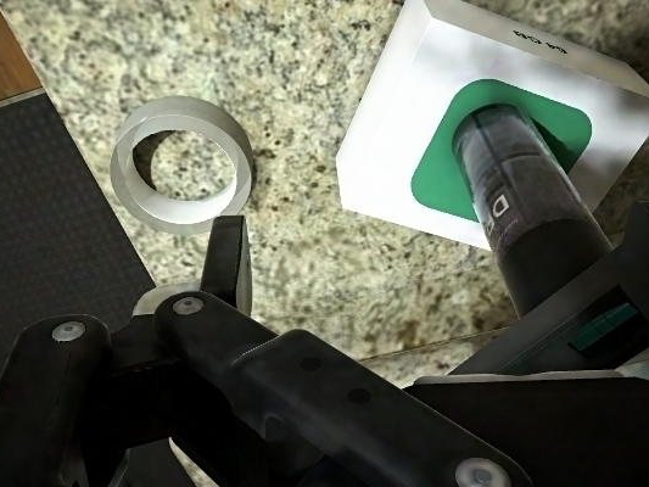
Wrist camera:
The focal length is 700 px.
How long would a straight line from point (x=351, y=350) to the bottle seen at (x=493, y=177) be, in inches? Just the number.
9.2
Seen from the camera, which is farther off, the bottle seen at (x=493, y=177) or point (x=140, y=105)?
point (x=140, y=105)
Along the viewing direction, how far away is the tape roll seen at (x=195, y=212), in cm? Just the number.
52.1
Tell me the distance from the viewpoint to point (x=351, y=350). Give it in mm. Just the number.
557
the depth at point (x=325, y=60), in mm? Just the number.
474
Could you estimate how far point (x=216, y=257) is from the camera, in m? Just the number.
0.134
